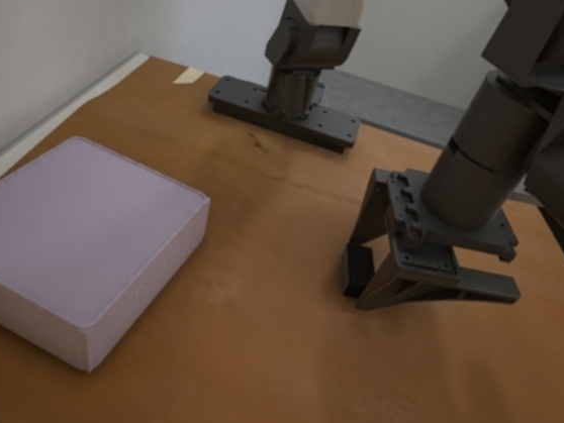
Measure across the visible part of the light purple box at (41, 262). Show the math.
Physical span: about 16.3 cm
Endpoints: (5, 326), (107, 149)
Span in pixels = sqrt((107 - 5)^2 + (326 - 149)^2) = 204 px
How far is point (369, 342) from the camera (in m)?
0.375
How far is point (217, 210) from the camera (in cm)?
45.6
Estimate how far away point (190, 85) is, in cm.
63.6
